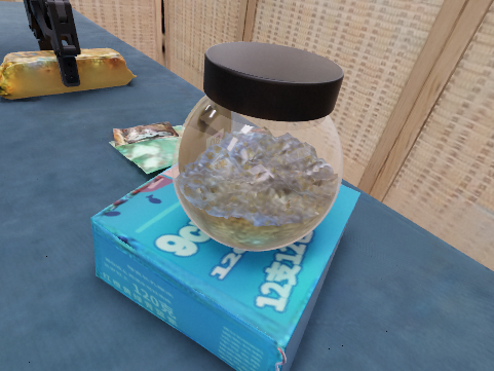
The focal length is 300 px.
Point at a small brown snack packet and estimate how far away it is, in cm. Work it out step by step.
Location: (131, 137)
Edges: (114, 137), (173, 129)
Size in pixels = √((173 - 114)² + (137 - 129)²) = 60 px
Actual size ≈ 7.2 cm
Distance = focal length × actual size / size in pixels = 300 × 7.2 / 60 = 36.0 cm
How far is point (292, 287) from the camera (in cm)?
16.4
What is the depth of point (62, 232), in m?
0.243
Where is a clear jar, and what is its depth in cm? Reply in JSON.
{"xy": [234, 163], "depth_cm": 13.4}
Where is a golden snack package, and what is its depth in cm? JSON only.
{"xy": [19, 68], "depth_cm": 39.2}
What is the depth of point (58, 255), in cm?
22.6
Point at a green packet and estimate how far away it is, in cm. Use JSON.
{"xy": [150, 151], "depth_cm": 33.4}
